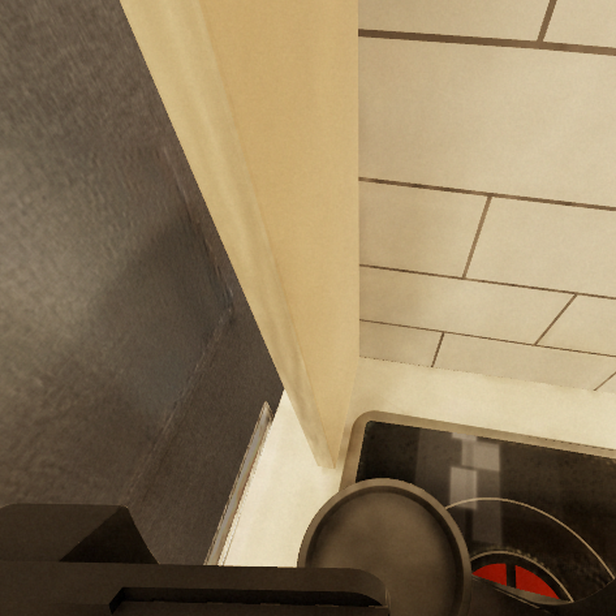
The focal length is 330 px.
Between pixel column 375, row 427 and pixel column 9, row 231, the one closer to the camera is pixel column 375, row 427.
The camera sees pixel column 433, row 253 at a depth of 139 mm.
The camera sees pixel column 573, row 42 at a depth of 86 mm.
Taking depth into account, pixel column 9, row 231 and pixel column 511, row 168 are 271 mm apart.
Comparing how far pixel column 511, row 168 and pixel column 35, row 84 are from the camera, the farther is pixel column 35, row 84.
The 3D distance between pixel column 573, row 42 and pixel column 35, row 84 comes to 283 mm.
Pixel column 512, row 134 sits 103 mm from the camera.
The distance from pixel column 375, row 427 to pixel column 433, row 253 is 95 mm.
